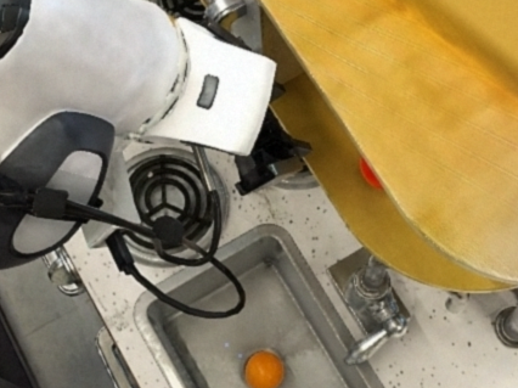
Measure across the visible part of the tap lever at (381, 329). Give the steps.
Real size ≈ 7.2 cm
Endpoints: (345, 354), (403, 315)
Size in the image = √((403 − 345)² + (354 − 315)²) = 70 px
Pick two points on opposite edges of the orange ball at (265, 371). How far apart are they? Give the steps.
Real size ≈ 3.9 cm
Endpoints: (245, 371), (283, 371)
Size in the image = 283 − 245 = 38 px
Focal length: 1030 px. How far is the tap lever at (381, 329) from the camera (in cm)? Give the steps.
Distance from the camera = focal length × real size ÷ size in the image = 1030 × 7.2 ÷ 70 = 105.9 cm
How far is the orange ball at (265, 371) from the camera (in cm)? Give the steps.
Distance from the camera = focal length × real size ÷ size in the image = 1030 × 3.9 ÷ 38 = 105.7 cm
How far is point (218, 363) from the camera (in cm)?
112.9
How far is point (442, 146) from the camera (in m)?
0.715
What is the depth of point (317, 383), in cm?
112.4
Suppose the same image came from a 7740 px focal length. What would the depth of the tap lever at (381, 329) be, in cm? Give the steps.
Distance from the camera = focal length × real size ÷ size in the image = 7740 × 7.2 ÷ 70 = 796.1 cm
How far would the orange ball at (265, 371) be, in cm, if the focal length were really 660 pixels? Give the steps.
Distance from the camera = focal length × real size ÷ size in the image = 660 × 3.9 ÷ 38 = 67.7 cm
